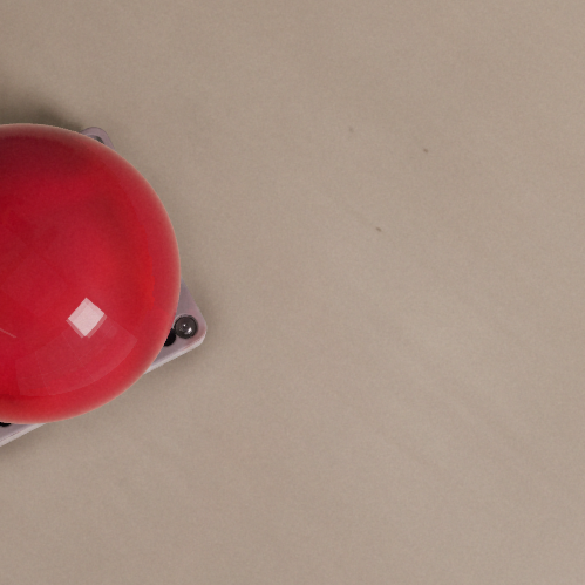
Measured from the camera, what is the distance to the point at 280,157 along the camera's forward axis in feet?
1.014

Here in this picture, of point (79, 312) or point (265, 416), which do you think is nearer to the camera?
point (79, 312)

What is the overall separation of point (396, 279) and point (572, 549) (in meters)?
0.116

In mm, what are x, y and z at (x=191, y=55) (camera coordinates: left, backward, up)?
(38, -310, 88)

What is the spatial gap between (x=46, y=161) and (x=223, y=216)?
0.087 meters

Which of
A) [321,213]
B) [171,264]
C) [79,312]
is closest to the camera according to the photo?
[79,312]

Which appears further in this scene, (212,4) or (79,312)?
(212,4)

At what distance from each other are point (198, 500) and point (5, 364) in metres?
0.096

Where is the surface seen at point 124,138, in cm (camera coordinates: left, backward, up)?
(6.1, -30.2, 5.6)

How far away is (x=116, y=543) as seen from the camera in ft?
0.920

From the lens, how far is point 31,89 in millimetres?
300

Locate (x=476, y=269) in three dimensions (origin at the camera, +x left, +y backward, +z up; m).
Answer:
(-0.069, -0.313, 0.009)

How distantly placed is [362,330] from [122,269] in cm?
10.7

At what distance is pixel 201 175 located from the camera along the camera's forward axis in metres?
0.304

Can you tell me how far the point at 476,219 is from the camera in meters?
0.316

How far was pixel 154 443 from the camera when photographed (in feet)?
0.942

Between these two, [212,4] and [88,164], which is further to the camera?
[212,4]

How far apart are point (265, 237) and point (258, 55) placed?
0.230ft

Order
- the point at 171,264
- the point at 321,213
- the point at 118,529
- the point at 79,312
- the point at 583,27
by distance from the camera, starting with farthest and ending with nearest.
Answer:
the point at 583,27 > the point at 321,213 > the point at 118,529 > the point at 171,264 > the point at 79,312

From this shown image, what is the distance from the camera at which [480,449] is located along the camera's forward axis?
30.2cm

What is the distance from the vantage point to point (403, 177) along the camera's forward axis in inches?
12.38

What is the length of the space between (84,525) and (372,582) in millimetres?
100

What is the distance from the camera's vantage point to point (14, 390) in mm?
224
